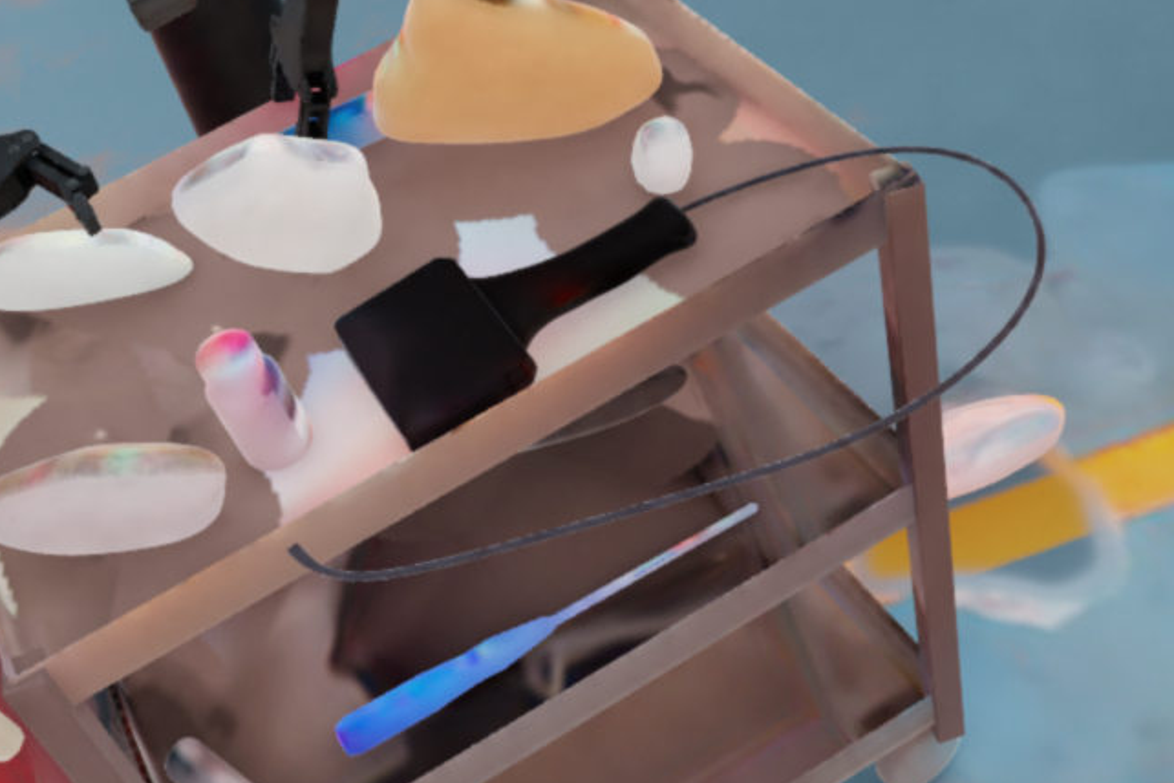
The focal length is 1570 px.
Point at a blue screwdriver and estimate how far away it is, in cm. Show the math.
Position in the image: (375, 727)
Opposite edges: (340, 742), (757, 504)
Size in the image = sqrt((757 - 340)^2 + (742 - 504)^2) = 480 px
True size: about 37.7 cm
Distance = focal length * true size / size in the image = 1570 * 37.7 / 480 = 123.3 cm
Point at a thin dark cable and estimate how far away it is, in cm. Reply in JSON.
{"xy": [452, 560], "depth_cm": 79.2}
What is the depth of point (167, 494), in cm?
91.3
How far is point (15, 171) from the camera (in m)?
0.876
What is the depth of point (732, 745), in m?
1.442
